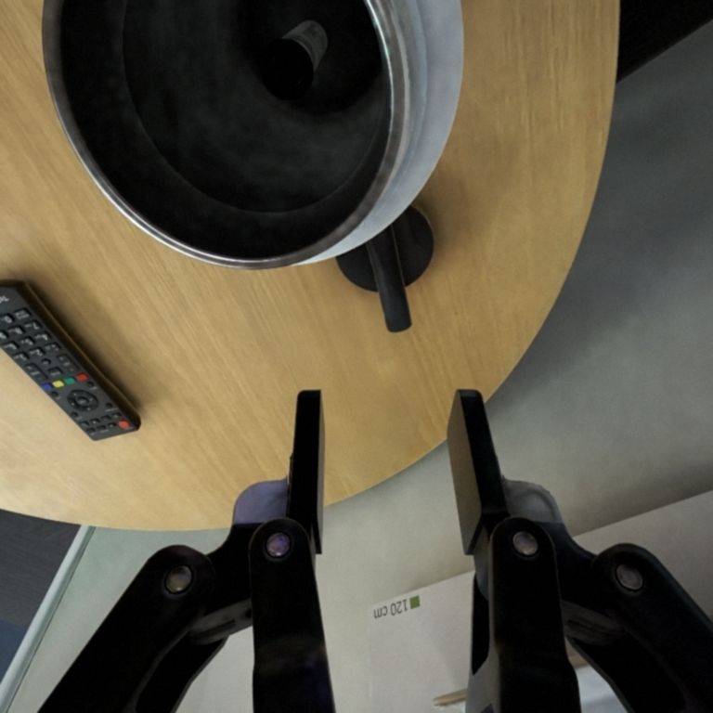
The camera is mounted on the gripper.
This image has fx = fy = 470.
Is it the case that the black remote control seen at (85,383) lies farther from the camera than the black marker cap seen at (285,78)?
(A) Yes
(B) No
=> (A)
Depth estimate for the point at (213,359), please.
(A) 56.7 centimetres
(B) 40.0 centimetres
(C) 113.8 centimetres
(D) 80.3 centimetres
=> (B)
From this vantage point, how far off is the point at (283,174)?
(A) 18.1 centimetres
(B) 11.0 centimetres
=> (A)
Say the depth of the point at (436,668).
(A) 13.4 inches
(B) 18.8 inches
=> (A)
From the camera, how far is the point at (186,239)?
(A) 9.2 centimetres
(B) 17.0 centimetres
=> (A)
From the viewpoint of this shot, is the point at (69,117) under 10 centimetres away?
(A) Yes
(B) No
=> (A)
